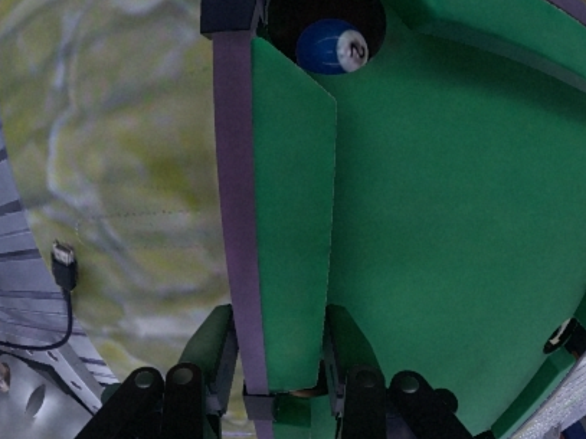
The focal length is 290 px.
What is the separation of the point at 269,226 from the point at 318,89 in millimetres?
35

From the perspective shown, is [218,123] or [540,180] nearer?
[218,123]

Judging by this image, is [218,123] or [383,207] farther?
[383,207]

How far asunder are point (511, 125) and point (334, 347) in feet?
0.32

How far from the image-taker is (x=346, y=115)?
0.08 m

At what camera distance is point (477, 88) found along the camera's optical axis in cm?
7.3

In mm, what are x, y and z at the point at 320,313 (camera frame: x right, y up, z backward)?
(8, -28, -84)

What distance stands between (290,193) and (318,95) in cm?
2.4

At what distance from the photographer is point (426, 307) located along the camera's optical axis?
107 millimetres

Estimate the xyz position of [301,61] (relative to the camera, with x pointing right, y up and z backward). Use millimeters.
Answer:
(3, 52, -85)

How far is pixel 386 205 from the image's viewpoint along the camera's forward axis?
8.9cm

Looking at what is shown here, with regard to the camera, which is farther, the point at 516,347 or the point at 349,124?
the point at 516,347

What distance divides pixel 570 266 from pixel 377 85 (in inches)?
5.61

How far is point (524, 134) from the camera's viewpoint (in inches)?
3.07

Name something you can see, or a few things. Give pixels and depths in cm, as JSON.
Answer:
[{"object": "black cable", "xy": [64, 281], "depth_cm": 15.6}]

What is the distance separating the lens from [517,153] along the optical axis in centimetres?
8.1

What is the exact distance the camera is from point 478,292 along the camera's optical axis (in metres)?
0.10

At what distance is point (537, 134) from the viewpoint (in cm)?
7.7
